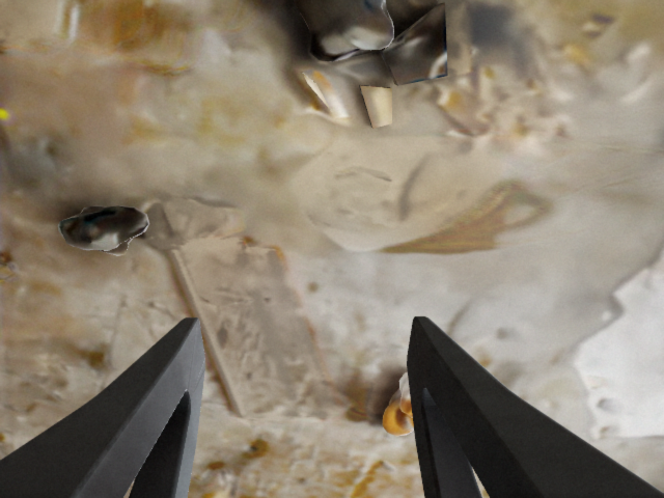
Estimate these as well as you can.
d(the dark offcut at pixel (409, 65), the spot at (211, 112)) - 0.07 meters.
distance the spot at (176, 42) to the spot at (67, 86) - 0.04 meters.
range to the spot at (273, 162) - 0.20 meters.
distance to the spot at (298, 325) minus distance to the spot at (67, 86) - 0.04 meters.
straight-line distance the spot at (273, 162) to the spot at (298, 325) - 0.07 meters.
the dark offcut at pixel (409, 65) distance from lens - 0.18 meters.
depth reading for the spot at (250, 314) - 0.22 meters.
